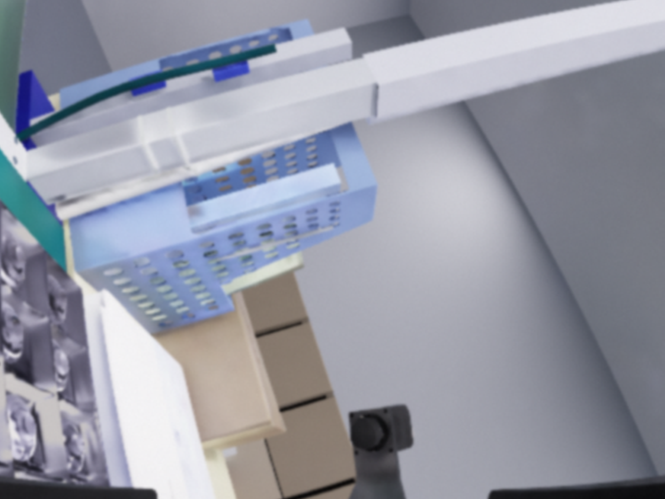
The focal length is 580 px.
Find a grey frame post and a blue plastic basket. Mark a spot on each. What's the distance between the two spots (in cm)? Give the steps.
Grey frame post: at (70, 176), depth ≈ 49.2 cm
Blue plastic basket: at (121, 240), depth ≈ 54.2 cm
Offset across the image ≈ 7.0 cm
Depth offset = 54.2 − 49.2 = 5.0 cm
Straight-line distance = √(offset across the image² + depth offset²) = √(7.0² + 5.0²) = 8.6 cm
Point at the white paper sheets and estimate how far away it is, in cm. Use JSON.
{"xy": [124, 344], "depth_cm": 49.4}
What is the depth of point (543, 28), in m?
0.54
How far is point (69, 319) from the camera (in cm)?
41.3
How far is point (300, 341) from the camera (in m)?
1.89
